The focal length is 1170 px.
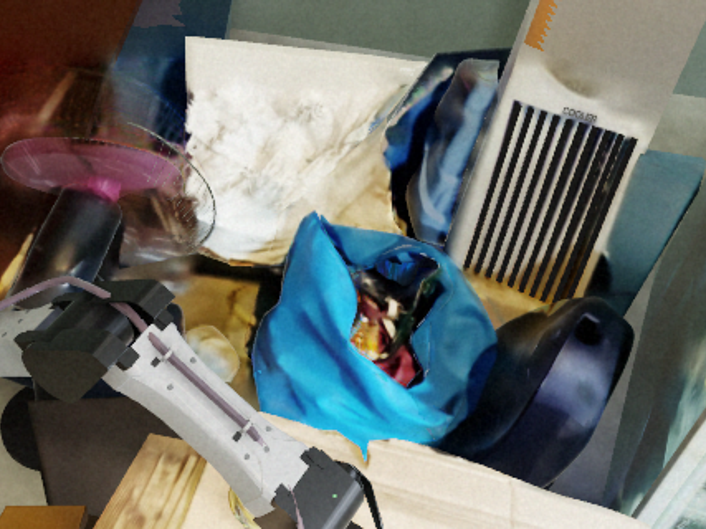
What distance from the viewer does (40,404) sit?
5.586 feet

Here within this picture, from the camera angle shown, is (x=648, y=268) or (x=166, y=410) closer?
(x=166, y=410)

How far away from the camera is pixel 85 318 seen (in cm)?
100.4

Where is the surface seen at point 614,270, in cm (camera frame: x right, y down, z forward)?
(40.0, 0.9, 180.8)

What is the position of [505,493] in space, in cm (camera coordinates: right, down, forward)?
(17.3, 26.1, 133.9)

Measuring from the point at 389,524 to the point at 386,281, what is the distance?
663 millimetres

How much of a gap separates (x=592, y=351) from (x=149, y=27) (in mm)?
1192

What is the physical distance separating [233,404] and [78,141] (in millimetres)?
673

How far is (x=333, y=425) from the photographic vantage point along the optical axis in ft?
5.99

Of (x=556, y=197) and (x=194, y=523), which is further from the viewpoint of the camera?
(x=556, y=197)

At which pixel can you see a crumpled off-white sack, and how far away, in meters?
(263, 114), 1.714 meters

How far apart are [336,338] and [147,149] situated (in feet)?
1.93

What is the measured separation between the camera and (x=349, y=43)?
8.230ft

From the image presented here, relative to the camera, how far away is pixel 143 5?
7.720ft

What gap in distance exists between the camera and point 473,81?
1.72 metres

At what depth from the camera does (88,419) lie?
5.571ft

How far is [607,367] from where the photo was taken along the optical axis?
1568 millimetres

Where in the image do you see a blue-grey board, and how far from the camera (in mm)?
(662, 210), 1717 mm

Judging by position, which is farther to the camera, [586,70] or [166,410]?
[586,70]
